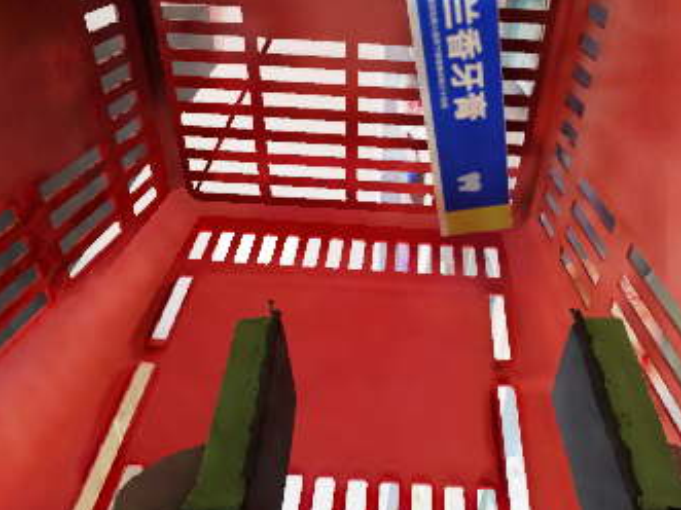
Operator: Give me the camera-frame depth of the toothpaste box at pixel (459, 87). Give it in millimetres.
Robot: 279 mm
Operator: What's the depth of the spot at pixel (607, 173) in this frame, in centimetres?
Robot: 24.9 cm
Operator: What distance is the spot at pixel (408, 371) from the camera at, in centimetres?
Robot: 28.6 cm
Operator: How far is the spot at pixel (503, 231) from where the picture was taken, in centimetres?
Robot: 37.0 cm
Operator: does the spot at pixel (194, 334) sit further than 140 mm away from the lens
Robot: yes
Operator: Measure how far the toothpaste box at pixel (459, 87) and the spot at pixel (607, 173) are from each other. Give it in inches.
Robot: 3.2 in
